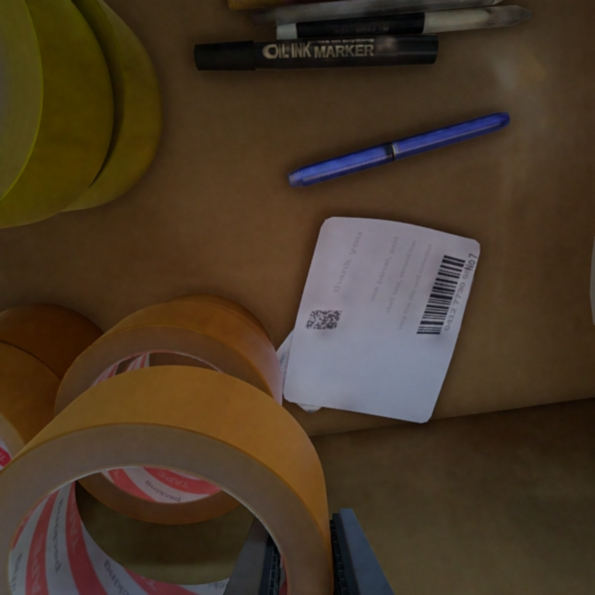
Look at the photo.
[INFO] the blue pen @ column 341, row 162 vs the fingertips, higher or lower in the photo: higher
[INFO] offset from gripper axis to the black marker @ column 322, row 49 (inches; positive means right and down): +0.4, -8.8
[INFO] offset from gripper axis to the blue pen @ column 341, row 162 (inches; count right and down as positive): +0.9, -6.7
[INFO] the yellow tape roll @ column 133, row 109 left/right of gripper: left
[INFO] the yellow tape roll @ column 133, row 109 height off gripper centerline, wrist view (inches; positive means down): -7.0
